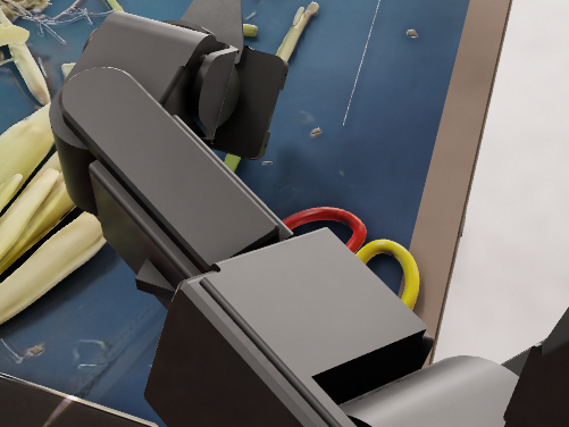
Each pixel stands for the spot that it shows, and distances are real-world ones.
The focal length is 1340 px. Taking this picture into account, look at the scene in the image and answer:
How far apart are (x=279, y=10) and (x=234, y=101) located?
215 millimetres

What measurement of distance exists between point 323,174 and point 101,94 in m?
0.27

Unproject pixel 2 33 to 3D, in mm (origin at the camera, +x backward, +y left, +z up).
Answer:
(-1003, 211, 135)

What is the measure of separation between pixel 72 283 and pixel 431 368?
34.8 centimetres

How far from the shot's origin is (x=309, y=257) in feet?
2.08

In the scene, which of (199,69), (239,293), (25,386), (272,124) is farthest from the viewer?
(272,124)

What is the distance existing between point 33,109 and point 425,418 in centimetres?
50.6

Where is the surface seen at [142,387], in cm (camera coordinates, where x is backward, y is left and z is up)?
(-84.3, 9.0, -11.0)

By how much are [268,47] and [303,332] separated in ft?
1.47

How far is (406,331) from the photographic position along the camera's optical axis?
0.61 m

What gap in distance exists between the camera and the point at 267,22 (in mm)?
1015

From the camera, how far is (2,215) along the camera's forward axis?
3.032ft

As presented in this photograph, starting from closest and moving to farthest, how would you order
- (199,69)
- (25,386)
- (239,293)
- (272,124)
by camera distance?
(239,293)
(199,69)
(25,386)
(272,124)

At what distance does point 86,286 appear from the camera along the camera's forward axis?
0.89 m

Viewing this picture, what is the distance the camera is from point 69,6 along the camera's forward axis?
1.03 meters

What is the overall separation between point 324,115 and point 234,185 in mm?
314

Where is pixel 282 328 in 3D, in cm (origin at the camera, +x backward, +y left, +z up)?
(-58.8, 0.1, -5.1)

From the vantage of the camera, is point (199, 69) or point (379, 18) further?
point (379, 18)

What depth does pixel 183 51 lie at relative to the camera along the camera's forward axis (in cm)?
73.0

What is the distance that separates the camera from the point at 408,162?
934mm

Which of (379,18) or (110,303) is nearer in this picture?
(110,303)

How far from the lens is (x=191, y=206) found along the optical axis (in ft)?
2.13
